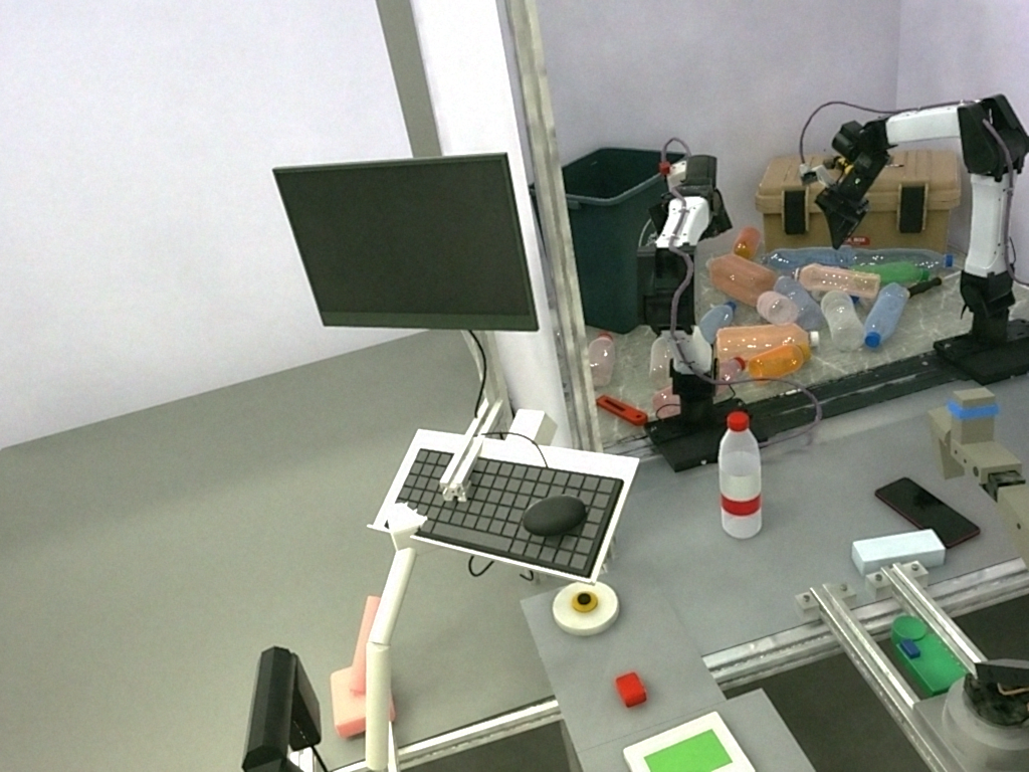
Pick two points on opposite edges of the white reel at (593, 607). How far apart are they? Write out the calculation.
True span ≈ 10.0 cm
Endpoints: (552, 610), (618, 606)
Span in pixels = √((618 − 552)² + (610 − 606)²) = 66 px
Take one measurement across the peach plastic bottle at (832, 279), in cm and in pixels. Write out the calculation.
True span ≈ 19.0 cm
Endpoints: (790, 274), (879, 285)
Span in pixels = √((879 − 790)² + (285 − 274)²) = 90 px
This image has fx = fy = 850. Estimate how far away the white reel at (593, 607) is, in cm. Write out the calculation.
Distance from the camera = focal length × true span / span in pixels = 850 × 10.0 / 66 = 128.8 cm
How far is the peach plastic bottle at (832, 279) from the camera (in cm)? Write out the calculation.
Distance from the camera = focal length × true span / span in pixels = 850 × 19.0 / 90 = 179.4 cm
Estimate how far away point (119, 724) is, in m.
1.29
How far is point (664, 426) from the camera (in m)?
1.62
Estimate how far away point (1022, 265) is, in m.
1.97
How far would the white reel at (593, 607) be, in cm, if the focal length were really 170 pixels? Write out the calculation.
Distance from the camera = focal length × true span / span in pixels = 170 × 10.0 / 66 = 25.8 cm
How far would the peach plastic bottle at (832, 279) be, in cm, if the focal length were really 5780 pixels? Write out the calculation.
Distance from the camera = focal length × true span / span in pixels = 5780 × 19.0 / 90 = 1220.2 cm
